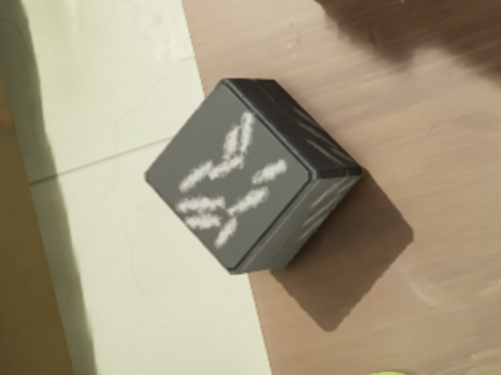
| the small black box at 275,165 width | 12.4 centimetres |
